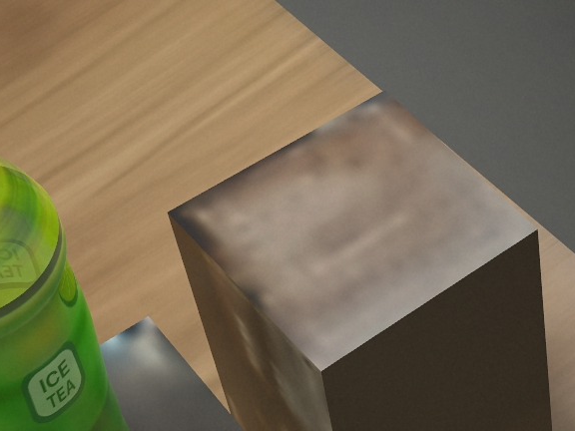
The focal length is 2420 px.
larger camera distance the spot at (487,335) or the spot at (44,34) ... the spot at (44,34)
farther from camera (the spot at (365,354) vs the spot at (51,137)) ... the spot at (51,137)
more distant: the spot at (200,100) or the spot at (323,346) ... the spot at (200,100)
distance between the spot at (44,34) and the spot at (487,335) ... 36.7 cm
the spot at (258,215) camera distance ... 89.2 cm
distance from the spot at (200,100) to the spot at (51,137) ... 7.2 cm
